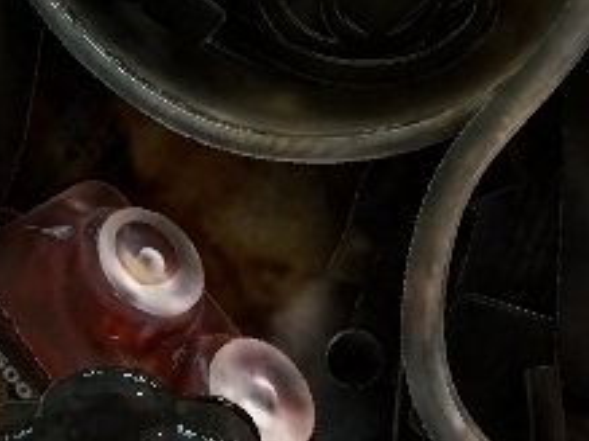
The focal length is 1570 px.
estimated depth of the spot at x=552, y=205: 27 cm
the spot at x=332, y=412 depth value: 27 cm
distance between the spot at x=205, y=68 and the spot at x=240, y=278: 4 cm
the spot at x=205, y=68 distance from viewpoint: 26 cm
